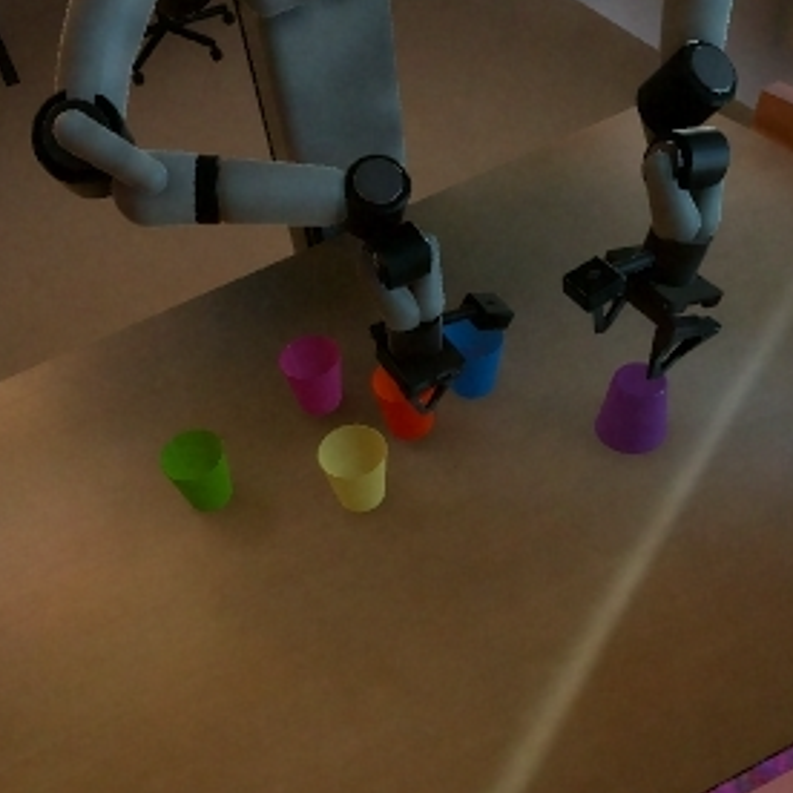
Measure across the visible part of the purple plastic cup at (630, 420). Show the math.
Physical size: about 10.4 cm
Edge pixels: (630, 362), (630, 453)
Size in pixels = 453 - 362 = 91 px
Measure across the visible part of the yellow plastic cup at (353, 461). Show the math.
Physical size: about 10.0 cm
Edge pixels: (353, 425), (353, 510)
Size in pixels = 510 - 425 = 85 px
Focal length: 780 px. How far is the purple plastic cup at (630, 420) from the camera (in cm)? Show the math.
Distance = focal length * physical size / size in pixels = 780 * 10.4 / 91 = 89.1 cm
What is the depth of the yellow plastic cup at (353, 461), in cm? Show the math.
Distance = focal length * physical size / size in pixels = 780 * 10.0 / 85 = 91.8 cm
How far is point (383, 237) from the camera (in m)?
0.747
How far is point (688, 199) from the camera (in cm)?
70.3
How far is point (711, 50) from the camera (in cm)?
67.3
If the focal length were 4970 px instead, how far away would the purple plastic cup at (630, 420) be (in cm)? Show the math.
Distance = focal length * physical size / size in pixels = 4970 * 10.4 / 91 = 568.0 cm
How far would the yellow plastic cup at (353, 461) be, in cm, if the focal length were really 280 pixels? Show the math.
Distance = focal length * physical size / size in pixels = 280 * 10.0 / 85 = 32.9 cm
